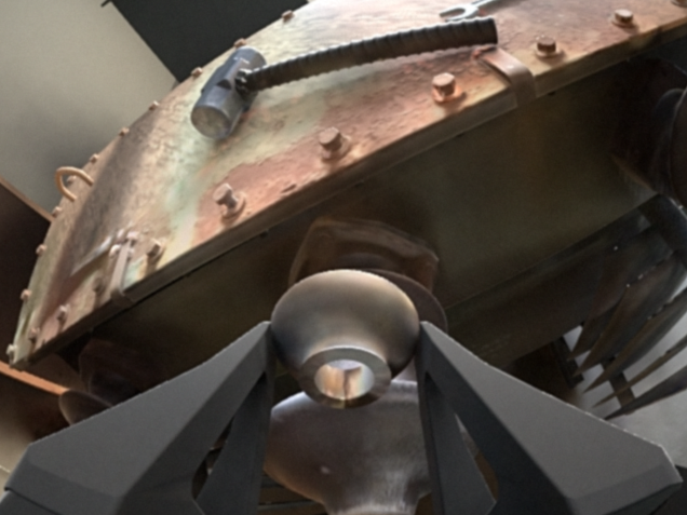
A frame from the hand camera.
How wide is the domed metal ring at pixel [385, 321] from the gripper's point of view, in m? I'd put it at 0.035 m.
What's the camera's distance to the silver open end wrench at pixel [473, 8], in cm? About 29.2 cm.
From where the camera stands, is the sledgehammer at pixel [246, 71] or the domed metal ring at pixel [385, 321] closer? The domed metal ring, by the look of it.
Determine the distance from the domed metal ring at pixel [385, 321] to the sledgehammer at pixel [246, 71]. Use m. My estimate is 0.337 m.
